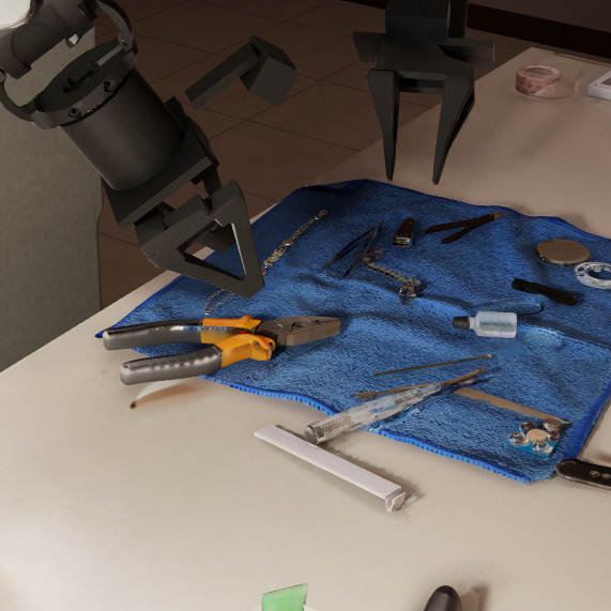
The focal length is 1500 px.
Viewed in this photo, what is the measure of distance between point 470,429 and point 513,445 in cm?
3.1

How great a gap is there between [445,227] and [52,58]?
0.340 m

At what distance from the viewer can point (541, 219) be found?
3.810 ft

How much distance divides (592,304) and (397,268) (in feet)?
0.471

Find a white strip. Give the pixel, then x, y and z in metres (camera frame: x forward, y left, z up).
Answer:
(322, 457), at (0.878, -0.010, -0.089)

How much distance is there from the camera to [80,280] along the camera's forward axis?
4.288ft

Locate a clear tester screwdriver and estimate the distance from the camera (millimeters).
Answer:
[406, 398], 924 millimeters

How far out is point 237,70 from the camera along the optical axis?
889mm

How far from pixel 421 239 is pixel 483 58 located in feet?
0.467

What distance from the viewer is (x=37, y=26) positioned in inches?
32.56

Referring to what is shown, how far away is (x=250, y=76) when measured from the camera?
0.890 meters

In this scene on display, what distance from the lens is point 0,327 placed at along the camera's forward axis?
4.047 ft

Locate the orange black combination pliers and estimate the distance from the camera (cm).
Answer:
(223,332), 98.9 cm

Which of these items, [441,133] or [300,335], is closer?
[300,335]

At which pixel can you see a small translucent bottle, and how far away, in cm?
(494, 324), 100.3 cm

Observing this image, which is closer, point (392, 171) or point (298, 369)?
point (298, 369)

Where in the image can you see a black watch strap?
(602, 473)

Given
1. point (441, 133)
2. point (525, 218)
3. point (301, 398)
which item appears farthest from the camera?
point (525, 218)

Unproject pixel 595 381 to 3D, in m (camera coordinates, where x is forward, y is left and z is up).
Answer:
(0.968, -0.187, -0.049)

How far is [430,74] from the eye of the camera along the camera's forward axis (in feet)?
3.562

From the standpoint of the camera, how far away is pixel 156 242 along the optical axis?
0.875 meters

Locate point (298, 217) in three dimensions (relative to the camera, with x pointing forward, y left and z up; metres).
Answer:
(1.171, 0.006, 0.068)
